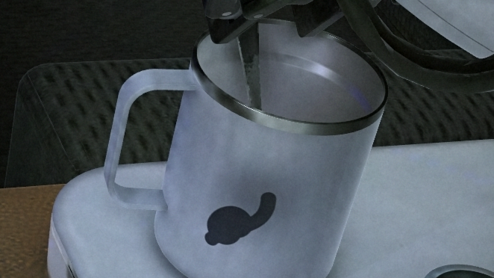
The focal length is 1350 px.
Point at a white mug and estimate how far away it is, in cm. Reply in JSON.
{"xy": [294, 190], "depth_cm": 57.1}
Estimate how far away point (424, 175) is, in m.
0.723
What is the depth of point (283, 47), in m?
0.626
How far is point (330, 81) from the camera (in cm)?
62.5
